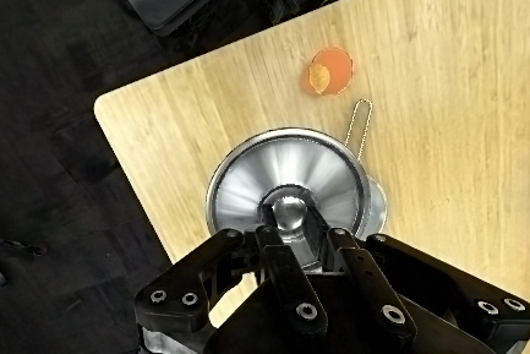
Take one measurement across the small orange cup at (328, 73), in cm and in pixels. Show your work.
Real size: about 4.2 cm
Edge pixels: (313, 58), (344, 89)
Size in pixels = sqrt((344 - 313)^2 + (89 - 58)^2) = 44 px
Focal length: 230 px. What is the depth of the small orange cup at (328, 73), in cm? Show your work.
Depth = focal length * real size / size in pixels = 230 * 4.2 / 44 = 22.0 cm
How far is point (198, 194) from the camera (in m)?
0.310
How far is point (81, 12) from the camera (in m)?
0.868
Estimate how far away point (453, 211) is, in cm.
32.1
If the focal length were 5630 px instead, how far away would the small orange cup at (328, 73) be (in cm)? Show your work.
Depth = focal length * real size / size in pixels = 5630 * 4.2 / 44 = 537.4 cm
